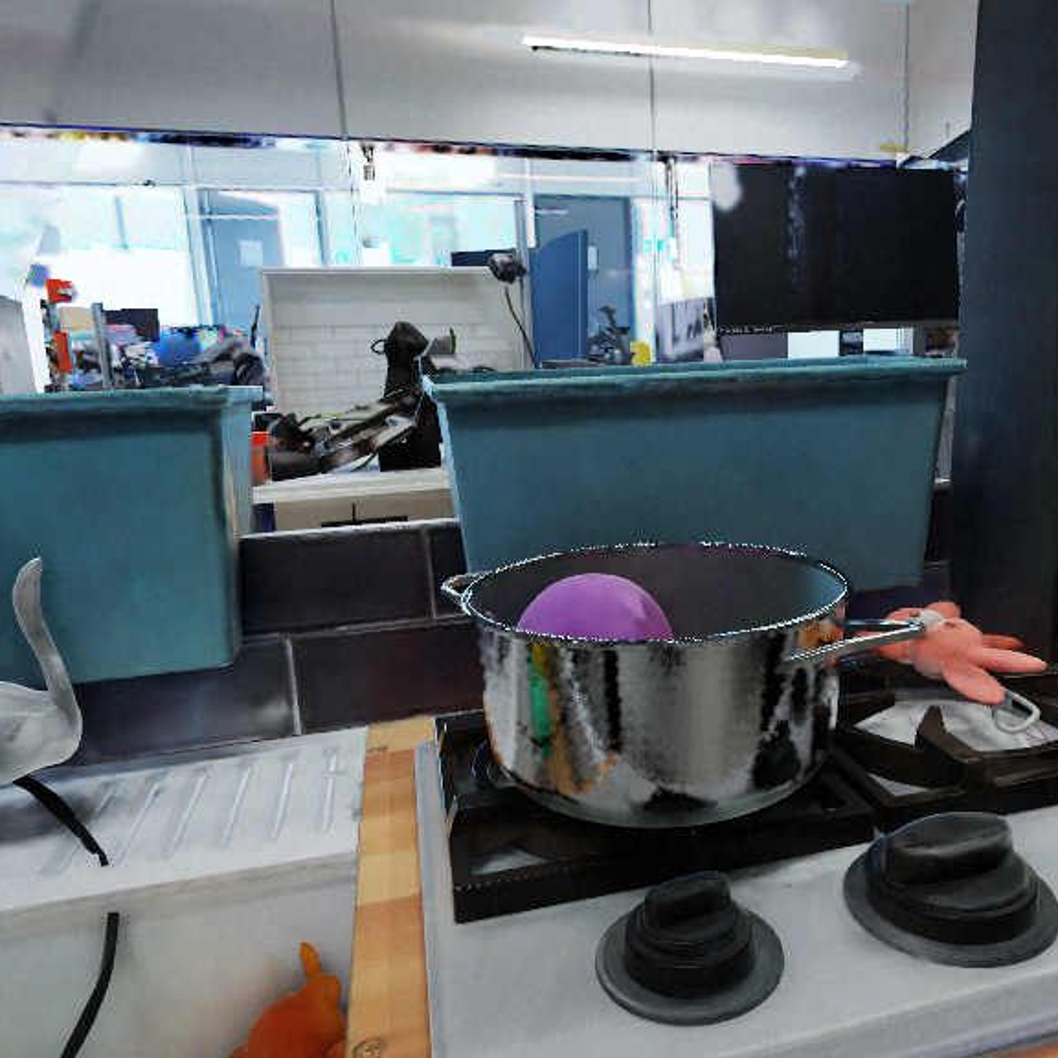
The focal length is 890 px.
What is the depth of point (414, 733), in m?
0.43
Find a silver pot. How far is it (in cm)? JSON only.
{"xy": [752, 735], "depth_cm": 25.3}
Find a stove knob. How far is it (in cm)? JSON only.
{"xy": [686, 956], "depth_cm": 22.4}
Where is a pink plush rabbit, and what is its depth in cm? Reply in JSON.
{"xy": [961, 656], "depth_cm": 35.5}
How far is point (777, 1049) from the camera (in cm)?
20.8
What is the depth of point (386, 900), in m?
0.30
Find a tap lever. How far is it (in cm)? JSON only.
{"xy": [32, 621], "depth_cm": 32.7}
